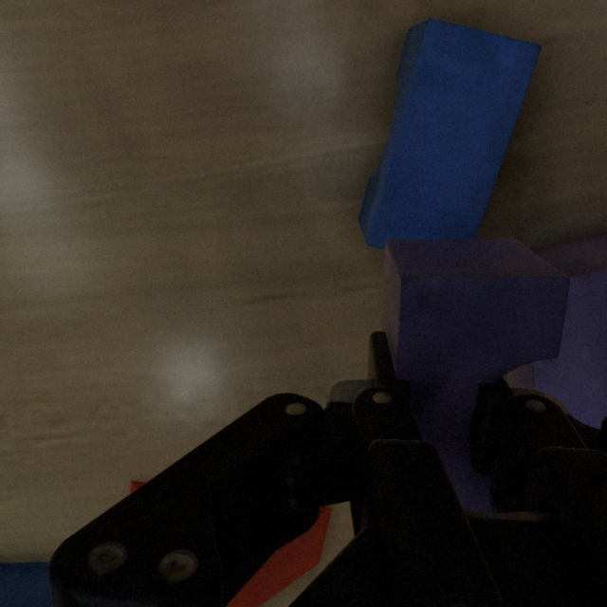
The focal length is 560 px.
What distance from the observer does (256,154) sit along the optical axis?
0.23 meters

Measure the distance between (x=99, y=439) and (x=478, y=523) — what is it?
0.759 ft

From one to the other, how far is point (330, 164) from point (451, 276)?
116 mm

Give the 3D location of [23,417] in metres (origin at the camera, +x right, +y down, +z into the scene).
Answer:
(-0.136, 0.056, 0.273)

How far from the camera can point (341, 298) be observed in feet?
0.82

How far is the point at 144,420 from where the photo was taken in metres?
0.27

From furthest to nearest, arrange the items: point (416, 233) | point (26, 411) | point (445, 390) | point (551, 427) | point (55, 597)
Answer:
1. point (26, 411)
2. point (416, 233)
3. point (445, 390)
4. point (551, 427)
5. point (55, 597)

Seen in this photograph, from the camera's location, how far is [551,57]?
21.2 cm

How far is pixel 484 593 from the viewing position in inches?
2.65

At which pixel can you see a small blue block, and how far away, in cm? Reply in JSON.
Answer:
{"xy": [450, 94], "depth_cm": 18.1}

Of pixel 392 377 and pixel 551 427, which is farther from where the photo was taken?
pixel 392 377

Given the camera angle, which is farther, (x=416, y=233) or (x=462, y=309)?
(x=416, y=233)

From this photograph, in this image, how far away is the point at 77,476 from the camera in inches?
11.26

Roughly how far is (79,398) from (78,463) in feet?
0.12

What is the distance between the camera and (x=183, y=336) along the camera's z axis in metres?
0.26

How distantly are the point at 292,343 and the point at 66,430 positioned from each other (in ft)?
0.40

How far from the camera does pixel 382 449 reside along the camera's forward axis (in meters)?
0.09

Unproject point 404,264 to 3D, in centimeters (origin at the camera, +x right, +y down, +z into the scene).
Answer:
(2.4, -0.9, 13.5)
